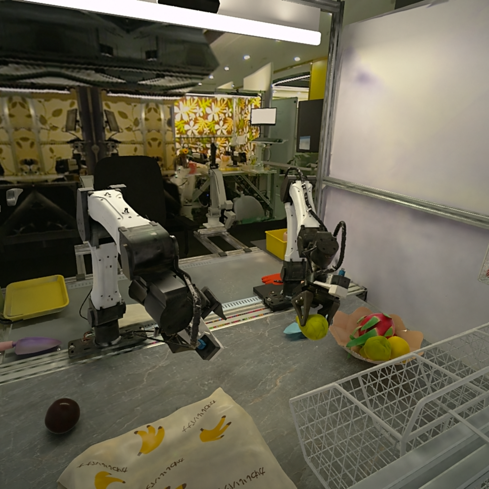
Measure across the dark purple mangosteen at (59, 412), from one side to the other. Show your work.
Physical span ≈ 6.4 cm
Edges: (51, 404), (73, 426)
Span in pixels = sqrt((73 - 51)^2 + (426 - 404)^2) = 31 px
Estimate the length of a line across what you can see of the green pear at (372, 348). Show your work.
Physical span ≈ 7.5 cm
Edges: (361, 348), (391, 348)
Span in pixels = 391 - 361 = 30 px
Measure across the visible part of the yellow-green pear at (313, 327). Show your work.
Physical span ≈ 6.7 cm
Edges: (298, 327), (328, 327)
Span in pixels = 328 - 298 = 30 px
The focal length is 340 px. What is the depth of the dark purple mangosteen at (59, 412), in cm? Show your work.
Distance from the camera = focal length * physical span / span in pixels = 340 * 6.4 / 31 = 70.2 cm
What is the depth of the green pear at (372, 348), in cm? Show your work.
Distance from the camera = focal length * physical span / span in pixels = 340 * 7.5 / 30 = 85.0 cm
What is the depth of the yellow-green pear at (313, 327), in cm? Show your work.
Distance from the camera = focal length * physical span / span in pixels = 340 * 6.7 / 30 = 75.9 cm
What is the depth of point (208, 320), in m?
1.08
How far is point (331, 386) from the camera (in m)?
0.31
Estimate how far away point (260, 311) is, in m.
1.15
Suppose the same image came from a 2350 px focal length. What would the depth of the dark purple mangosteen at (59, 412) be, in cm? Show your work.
Distance from the camera = focal length * physical span / span in pixels = 2350 * 6.4 / 31 = 485.2 cm
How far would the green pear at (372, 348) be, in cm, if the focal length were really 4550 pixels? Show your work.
Distance from the camera = focal length * physical span / span in pixels = 4550 * 7.5 / 30 = 1137.5 cm
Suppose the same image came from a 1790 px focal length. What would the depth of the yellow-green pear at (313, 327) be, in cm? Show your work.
Distance from the camera = focal length * physical span / span in pixels = 1790 * 6.7 / 30 = 399.8 cm
